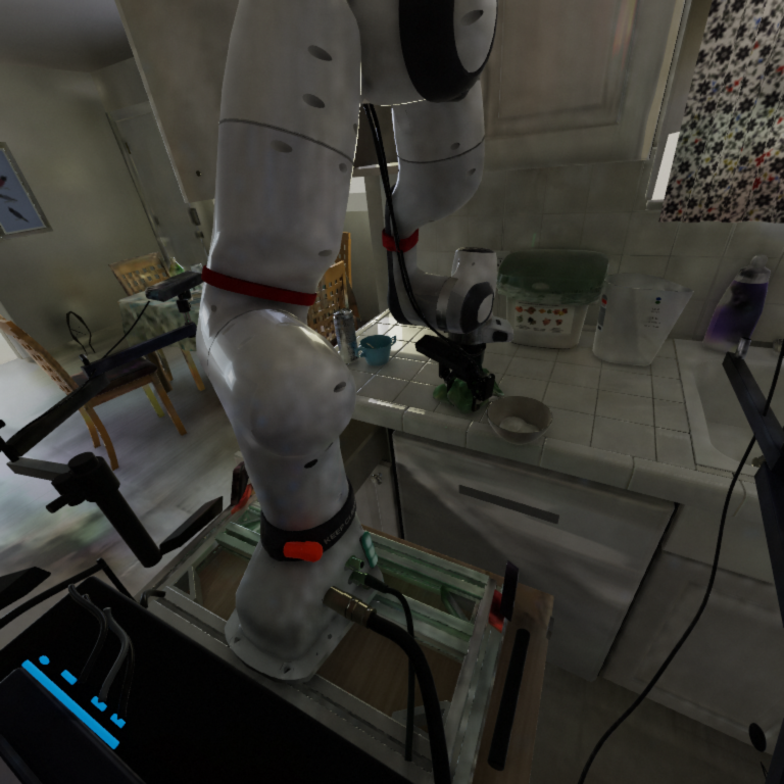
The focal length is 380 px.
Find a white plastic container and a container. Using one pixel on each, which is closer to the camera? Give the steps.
White plastic container: pixel (643, 311), depth ≈ 89.6 cm
Container: pixel (544, 310), depth ≈ 104.3 cm
Comparison: 89.6 < 104.3
Closer: white plastic container
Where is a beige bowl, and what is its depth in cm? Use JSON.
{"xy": [537, 418], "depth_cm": 78.7}
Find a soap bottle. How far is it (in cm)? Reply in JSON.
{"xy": [747, 308], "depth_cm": 92.4}
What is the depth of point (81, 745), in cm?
25.1
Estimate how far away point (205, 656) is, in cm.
31.6
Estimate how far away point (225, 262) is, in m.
0.328
